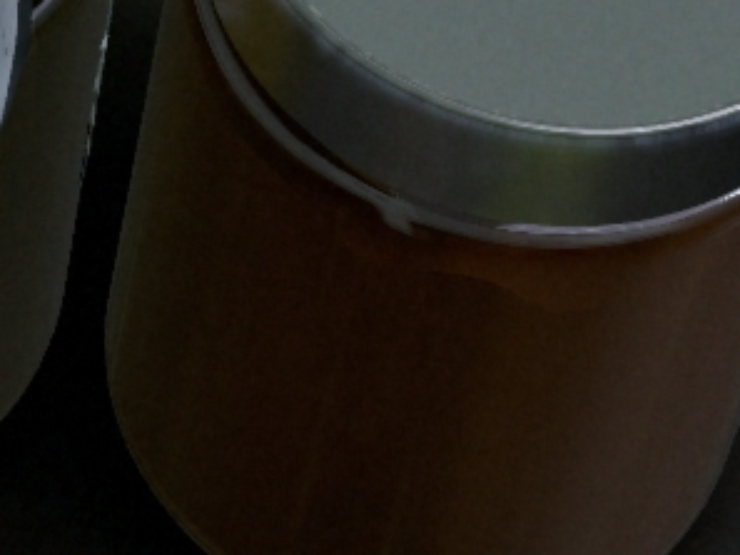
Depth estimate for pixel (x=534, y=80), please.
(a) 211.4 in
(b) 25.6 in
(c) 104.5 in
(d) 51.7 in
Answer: (b)
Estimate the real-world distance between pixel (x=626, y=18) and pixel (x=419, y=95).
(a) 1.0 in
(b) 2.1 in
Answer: (a)
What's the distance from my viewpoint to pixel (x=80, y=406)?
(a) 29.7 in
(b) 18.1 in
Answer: (a)
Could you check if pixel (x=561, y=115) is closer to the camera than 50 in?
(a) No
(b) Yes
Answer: (b)
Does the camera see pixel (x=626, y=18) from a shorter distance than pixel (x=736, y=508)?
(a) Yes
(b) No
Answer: (a)
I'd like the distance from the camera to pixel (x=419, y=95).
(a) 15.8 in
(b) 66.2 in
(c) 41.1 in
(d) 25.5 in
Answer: (d)
